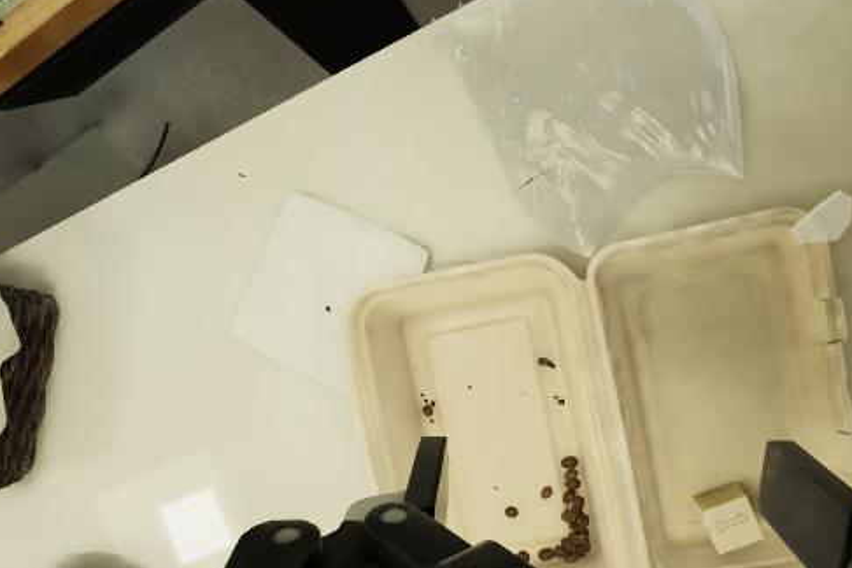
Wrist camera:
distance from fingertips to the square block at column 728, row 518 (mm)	239
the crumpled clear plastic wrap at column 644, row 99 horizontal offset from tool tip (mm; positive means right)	+68
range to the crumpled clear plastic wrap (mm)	367
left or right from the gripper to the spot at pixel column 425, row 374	left
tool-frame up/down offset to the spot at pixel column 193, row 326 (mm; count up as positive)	-30
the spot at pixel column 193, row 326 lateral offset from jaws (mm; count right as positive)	-263
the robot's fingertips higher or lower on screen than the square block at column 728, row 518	higher
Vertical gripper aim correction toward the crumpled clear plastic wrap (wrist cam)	up
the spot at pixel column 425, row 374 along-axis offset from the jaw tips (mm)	253
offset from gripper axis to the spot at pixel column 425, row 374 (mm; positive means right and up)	(-77, -55)
